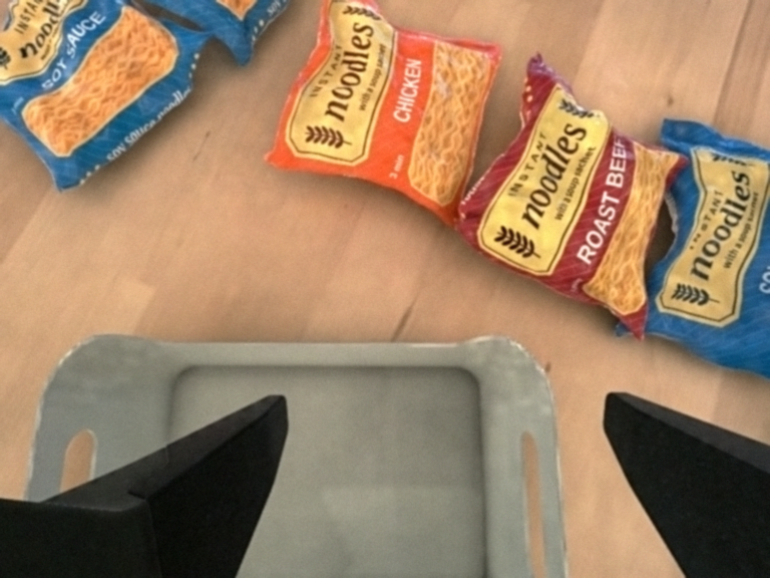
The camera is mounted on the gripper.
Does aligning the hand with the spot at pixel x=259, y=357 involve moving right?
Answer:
No
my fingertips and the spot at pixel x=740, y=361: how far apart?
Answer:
roughly 21.6 centimeters
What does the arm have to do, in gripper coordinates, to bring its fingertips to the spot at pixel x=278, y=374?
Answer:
The hand-frame displacement from the fingertips to the spot at pixel x=278, y=374 is 8.2 centimeters left, 4.8 centimeters down and 12.1 centimeters forward.
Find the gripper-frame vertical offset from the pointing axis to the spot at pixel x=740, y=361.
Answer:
The gripper's vertical error to the spot at pixel x=740, y=361, expressed in its own frame, is 3.5 centimeters down.
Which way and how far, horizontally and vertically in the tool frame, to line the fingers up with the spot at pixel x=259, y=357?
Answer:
It's 8.5 centimeters left and 2.9 centimeters down in the gripper's frame.
